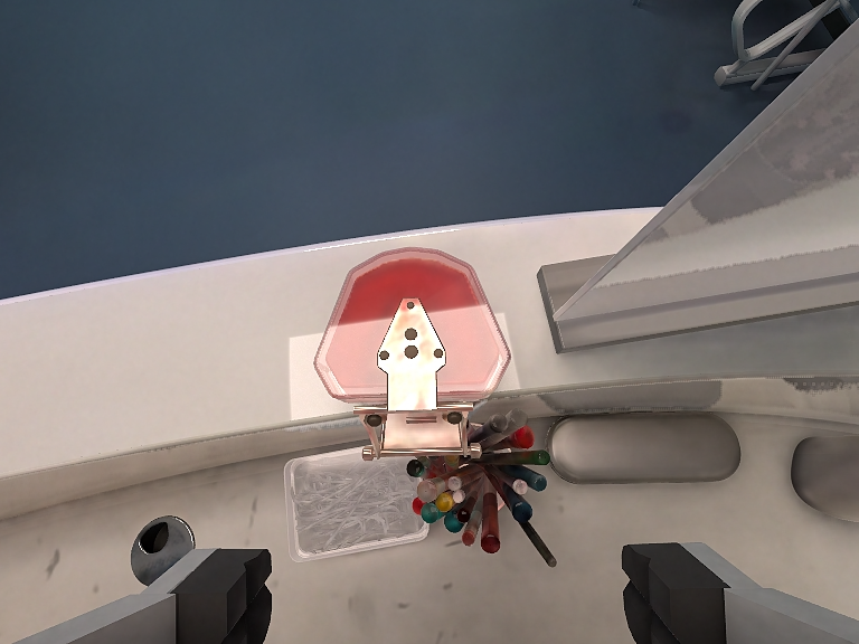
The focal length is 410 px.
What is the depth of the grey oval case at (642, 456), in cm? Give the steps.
Real span ≈ 6.2 cm
Edges: (642, 412), (643, 482)
Span in pixels = sqrt((643 - 642)^2 + (482 - 412)^2) = 70 px
Depth = focal length * real span / span in pixels = 410 * 6.2 / 70 = 36.3 cm
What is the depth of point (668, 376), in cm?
21.9
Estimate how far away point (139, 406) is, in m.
0.22
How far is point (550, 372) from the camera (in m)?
0.22
